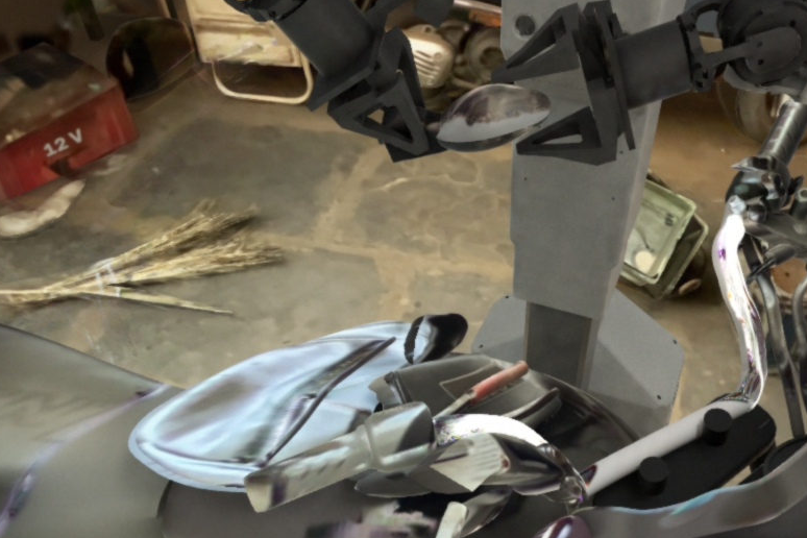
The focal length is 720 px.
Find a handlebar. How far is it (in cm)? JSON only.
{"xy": [530, 469], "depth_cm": 54.6}
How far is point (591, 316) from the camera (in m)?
1.235
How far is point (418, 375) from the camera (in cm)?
74.7
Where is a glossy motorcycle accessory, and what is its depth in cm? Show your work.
Location: (467, 118)
Edge pixels: (457, 99), (473, 152)
Span in pixels = sqrt((473 - 457)^2 + (152 - 99)^2) = 55 px
Actual span: about 4.9 cm
Distance from the camera = focal length * actual span / span in pixels = 720 * 4.9 / 55 = 64.1 cm
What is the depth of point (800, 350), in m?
0.684
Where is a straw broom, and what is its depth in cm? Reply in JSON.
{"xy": [194, 262], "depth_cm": 234.5}
